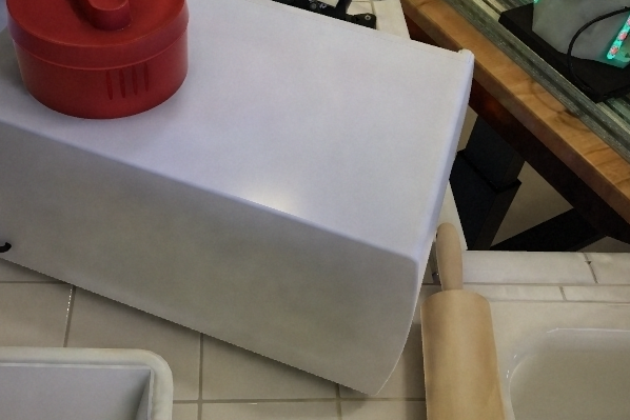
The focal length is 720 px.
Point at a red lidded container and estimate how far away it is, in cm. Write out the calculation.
Location: (128, 15)
Edges: (9, 33), (187, 33)
Apparent span = 187 − 9 = 178 px
True span ≈ 11.4 cm
Depth = focal length × true span / apparent span = 720 × 11.4 / 178 = 46.1 cm
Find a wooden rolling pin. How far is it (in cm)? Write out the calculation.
Location: (446, 335)
Edges: (421, 326), (492, 322)
Apparent span = √((492 − 421)² + (326 − 322)²) = 71 px
True span ≈ 5.7 cm
Depth = focal length × true span / apparent span = 720 × 5.7 / 71 = 57.8 cm
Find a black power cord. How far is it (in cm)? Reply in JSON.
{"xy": [0, 248], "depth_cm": 59.6}
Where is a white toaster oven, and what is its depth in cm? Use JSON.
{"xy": [300, 167], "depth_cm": 47.6}
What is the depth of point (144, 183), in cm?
47.6
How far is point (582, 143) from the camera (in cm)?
99.5
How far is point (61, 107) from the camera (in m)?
0.487
